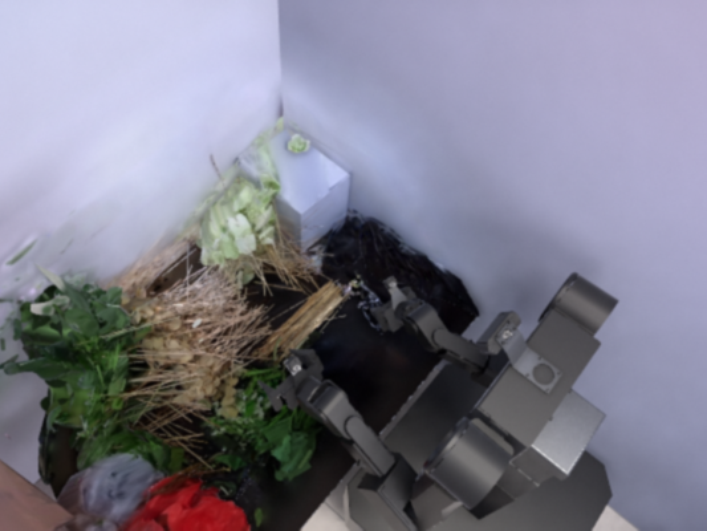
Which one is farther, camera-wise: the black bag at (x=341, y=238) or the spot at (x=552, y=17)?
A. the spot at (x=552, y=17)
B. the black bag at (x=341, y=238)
B
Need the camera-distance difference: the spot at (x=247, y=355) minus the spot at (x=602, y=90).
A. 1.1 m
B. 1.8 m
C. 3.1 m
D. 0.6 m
D
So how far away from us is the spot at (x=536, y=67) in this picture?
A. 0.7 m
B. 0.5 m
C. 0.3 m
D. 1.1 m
D
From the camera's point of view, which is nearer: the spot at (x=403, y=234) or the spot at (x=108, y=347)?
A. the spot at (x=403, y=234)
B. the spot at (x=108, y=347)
B
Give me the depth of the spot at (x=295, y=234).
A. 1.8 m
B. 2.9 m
A
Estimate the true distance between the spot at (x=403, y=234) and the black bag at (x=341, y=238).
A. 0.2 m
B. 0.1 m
A
